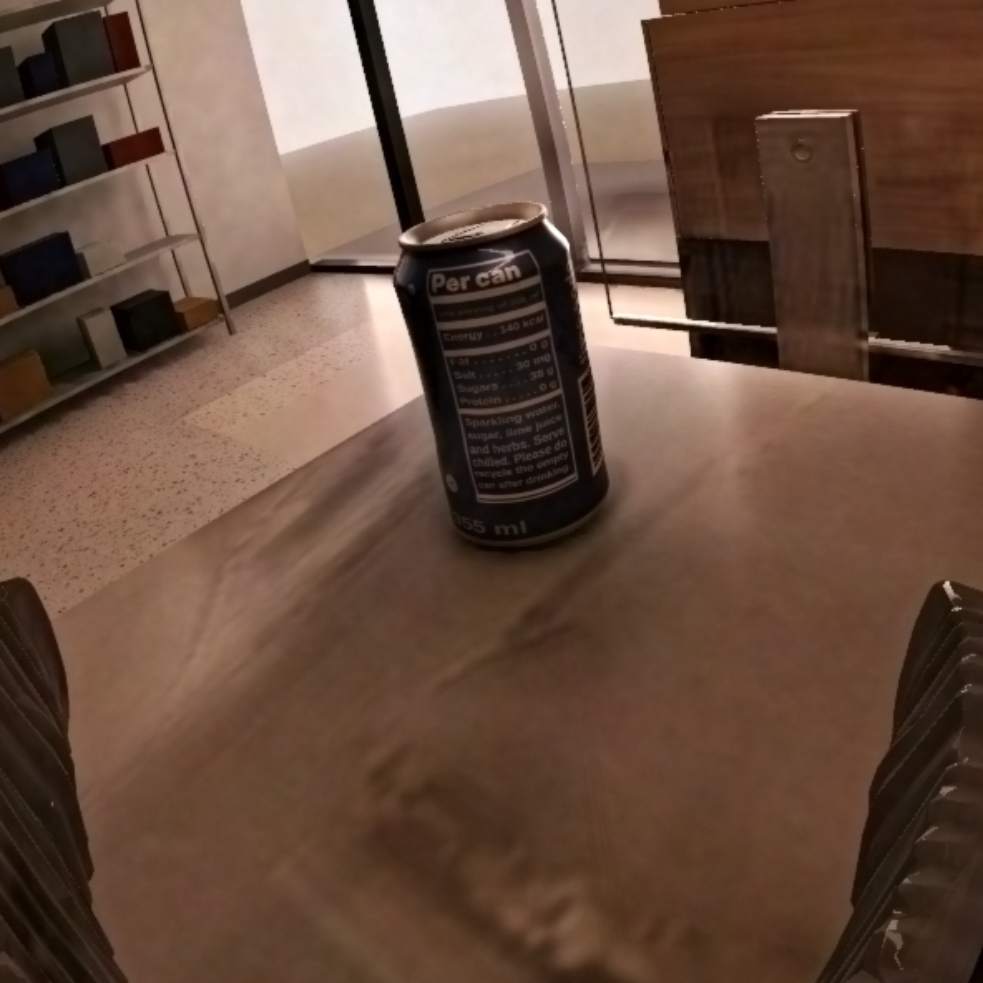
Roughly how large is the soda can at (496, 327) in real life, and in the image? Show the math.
Real size ≈ 13.0 cm
Edge pixels: (467, 209), (549, 539)
Size in the image = √((549 - 467)² + (539 - 209)²) = 340 px
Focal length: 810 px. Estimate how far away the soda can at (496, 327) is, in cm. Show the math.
Distance = focal length × real size / size in the image = 810 × 13.0 / 340 = 31.0 cm
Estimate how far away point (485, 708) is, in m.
0.23
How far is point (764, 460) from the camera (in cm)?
32.6
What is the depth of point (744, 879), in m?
0.16
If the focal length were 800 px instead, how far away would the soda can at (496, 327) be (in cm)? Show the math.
Distance = focal length × real size / size in the image = 800 × 13.0 / 340 = 30.6 cm
